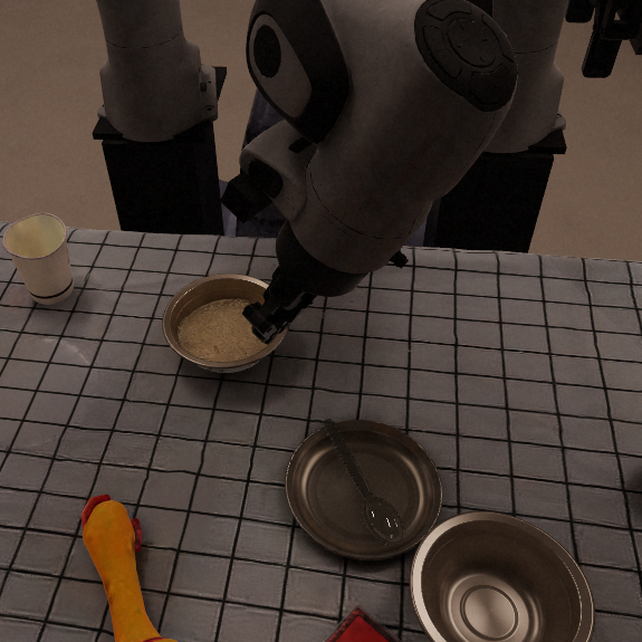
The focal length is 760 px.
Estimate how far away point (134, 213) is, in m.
1.212
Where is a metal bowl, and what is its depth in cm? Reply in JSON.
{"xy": [203, 286], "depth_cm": 83.4}
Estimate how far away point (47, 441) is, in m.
0.750
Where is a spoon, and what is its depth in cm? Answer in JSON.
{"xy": [392, 530], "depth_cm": 65.5}
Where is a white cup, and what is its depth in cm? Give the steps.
Position in the image: (38, 232)
Opposite edges: (23, 217), (68, 295)
Size in pixels = √((68 − 23)² + (295 − 217)²) = 90 px
Real size ≈ 10.3 cm
Depth = focal length × real size ÷ size in pixels = 760 × 10.3 ÷ 90 = 87.0 cm
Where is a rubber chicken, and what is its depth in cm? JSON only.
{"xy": [104, 517], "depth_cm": 64.0}
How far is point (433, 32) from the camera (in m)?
0.405
